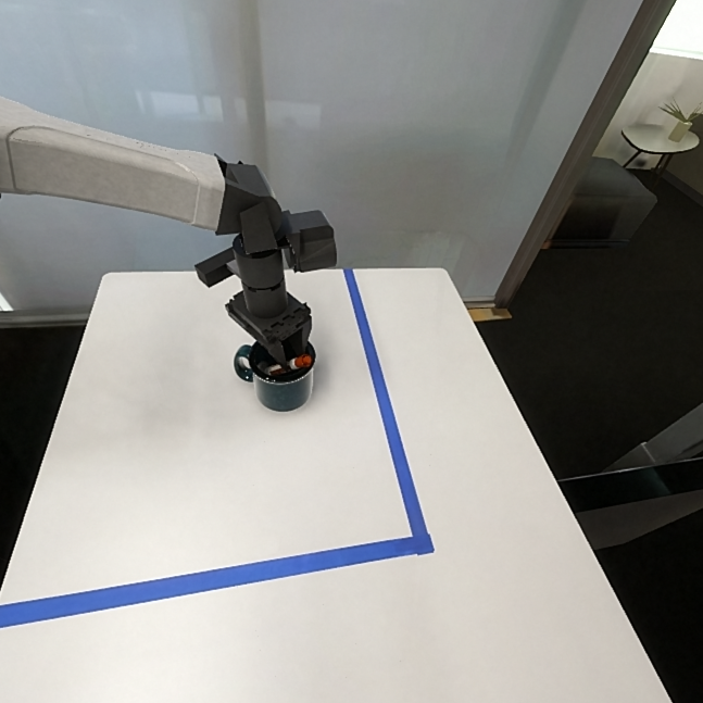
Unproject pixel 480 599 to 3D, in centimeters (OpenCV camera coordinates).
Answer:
(17.4, 33.1, 48.3)

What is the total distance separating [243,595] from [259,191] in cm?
46.8

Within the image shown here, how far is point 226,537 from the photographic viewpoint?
508mm

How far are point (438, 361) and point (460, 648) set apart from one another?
0.466m

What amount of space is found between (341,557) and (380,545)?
56 millimetres

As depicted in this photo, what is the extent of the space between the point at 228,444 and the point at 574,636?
538 mm

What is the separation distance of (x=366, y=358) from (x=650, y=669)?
59.5 cm

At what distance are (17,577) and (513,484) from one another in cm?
67.0

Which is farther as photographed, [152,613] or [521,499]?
[521,499]

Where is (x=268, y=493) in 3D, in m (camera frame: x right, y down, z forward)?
(-0.114, 0.211, 0.552)

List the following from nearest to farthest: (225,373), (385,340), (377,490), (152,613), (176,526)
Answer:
(152,613), (176,526), (377,490), (225,373), (385,340)

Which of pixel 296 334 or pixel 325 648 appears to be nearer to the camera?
pixel 325 648

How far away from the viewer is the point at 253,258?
1.522ft

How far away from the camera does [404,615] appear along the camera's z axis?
0.463 meters

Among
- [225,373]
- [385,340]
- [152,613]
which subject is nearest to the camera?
[152,613]

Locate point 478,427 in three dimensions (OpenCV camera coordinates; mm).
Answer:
(229, 141, 665)

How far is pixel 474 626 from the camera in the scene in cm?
46.1

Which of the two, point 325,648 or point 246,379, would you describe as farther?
point 246,379

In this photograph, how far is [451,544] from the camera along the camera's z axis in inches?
20.72

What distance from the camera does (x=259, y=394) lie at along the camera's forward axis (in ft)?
2.075

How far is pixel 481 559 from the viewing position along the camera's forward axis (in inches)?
20.35

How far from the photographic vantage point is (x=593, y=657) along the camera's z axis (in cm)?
44.9

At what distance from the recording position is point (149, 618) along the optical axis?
0.441m
